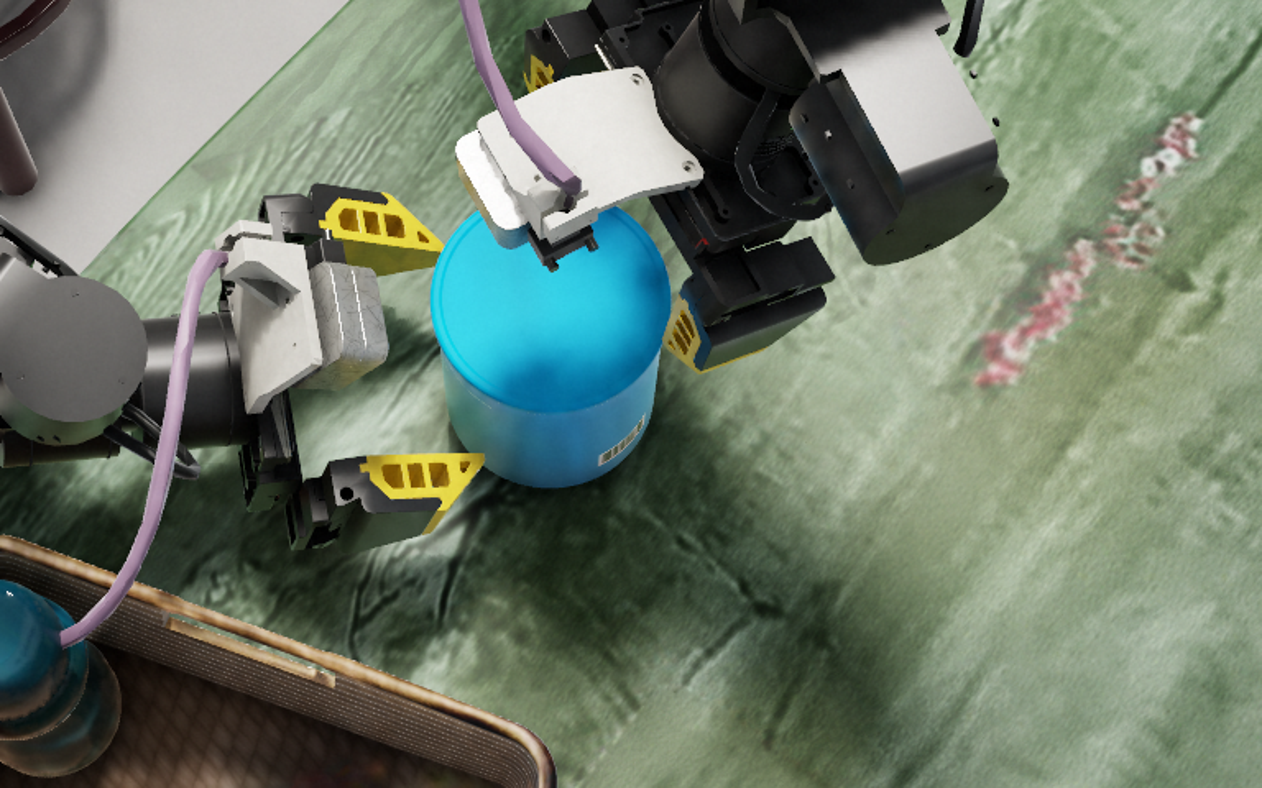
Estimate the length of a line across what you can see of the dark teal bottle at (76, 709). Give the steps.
Real span ≈ 5.6 cm
Edge pixels: (19, 771), (113, 671)
Span in the image = √((113 - 19)² + (771 - 671)²) = 137 px
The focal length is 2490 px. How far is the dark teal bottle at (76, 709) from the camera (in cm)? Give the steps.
Distance from the camera = focal length × real span / span in the image = 2490 × 5.6 / 137 = 101.8 cm
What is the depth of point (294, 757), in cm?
108.0
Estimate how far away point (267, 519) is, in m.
1.124
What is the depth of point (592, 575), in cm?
112.1
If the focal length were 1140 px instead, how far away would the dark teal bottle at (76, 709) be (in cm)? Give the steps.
Distance from the camera = focal length × real span / span in the image = 1140 × 5.6 / 137 = 46.6 cm
